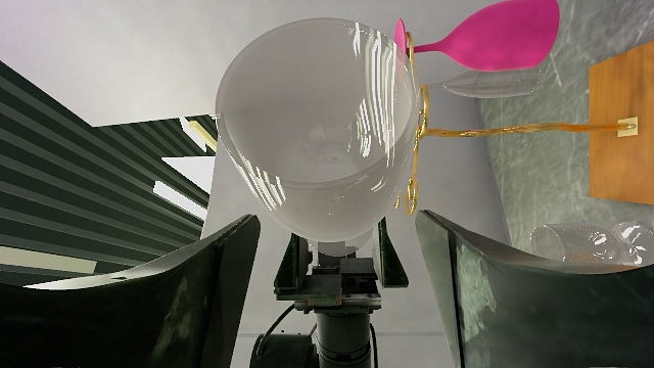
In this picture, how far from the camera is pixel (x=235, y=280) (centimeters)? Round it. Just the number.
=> 12
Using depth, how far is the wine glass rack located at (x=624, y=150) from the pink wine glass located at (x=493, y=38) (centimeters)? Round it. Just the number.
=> 27
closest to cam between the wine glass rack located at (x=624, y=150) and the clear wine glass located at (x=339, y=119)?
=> clear wine glass
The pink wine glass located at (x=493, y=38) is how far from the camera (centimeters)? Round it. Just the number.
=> 30
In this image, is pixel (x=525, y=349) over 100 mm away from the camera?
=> no
